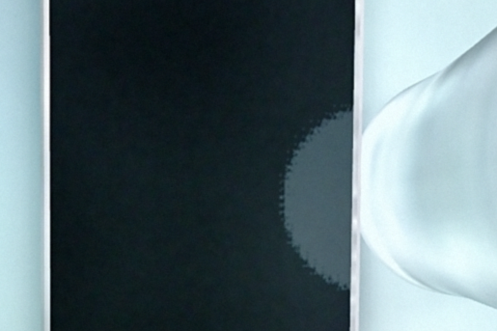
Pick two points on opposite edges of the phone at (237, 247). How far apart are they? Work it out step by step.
Actual span ~ 7.5 cm
Opposite edges: (40, 247), (359, 247)
Span in pixels = 359 - 40 = 319 px
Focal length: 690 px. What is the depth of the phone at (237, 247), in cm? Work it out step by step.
Distance = focal length * actual span / span in pixels = 690 * 7.5 / 319 = 16.2 cm
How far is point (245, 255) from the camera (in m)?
0.162
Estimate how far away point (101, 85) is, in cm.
16.1
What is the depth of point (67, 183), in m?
0.162
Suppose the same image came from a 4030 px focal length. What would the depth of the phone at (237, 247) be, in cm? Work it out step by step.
Distance = focal length * actual span / span in pixels = 4030 * 7.5 / 319 = 94.7 cm
